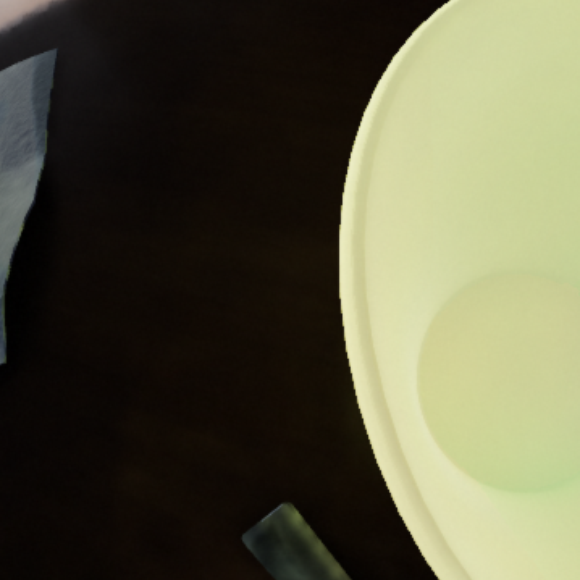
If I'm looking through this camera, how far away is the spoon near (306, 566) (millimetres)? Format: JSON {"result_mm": 96}
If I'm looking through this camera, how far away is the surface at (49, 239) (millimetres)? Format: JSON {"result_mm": 140}
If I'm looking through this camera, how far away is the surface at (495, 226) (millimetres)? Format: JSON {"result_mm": 88}
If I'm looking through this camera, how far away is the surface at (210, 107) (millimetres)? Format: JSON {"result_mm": 143}
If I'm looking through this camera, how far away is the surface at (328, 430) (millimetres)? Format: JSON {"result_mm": 109}
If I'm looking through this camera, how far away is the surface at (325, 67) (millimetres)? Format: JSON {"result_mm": 142}
